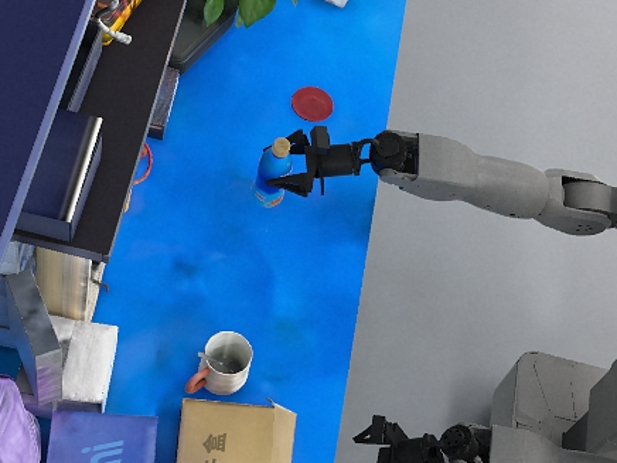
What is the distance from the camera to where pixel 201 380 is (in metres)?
2.03

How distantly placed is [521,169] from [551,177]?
3.03 inches

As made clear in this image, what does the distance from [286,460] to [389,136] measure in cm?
58.6

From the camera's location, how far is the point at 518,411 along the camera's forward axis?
275.3 cm

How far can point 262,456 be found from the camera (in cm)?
195.6

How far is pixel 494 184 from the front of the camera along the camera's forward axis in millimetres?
2139

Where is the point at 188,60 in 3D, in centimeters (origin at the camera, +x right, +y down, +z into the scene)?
(-23.7, -34.0, 235.2)

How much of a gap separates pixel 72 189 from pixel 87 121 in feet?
0.31

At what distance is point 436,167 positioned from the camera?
209.2 cm

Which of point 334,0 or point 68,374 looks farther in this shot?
point 334,0

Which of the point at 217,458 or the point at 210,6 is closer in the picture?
the point at 217,458

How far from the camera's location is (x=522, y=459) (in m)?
2.04

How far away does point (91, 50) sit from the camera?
1735 millimetres

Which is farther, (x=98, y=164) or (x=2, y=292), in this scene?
(x=2, y=292)

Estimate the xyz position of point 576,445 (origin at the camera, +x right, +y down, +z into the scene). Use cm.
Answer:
(59.4, 47.3, 262.3)

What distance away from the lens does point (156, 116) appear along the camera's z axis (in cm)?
226.2

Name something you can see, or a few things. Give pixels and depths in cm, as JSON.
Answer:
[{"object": "brown cardboard box", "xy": [245, 450], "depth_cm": 195.8}, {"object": "blue drink bottle", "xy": [265, 193], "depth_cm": 215.0}, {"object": "grey upright box", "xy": [33, 327], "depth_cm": 176.8}]

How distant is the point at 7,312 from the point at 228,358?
0.39m
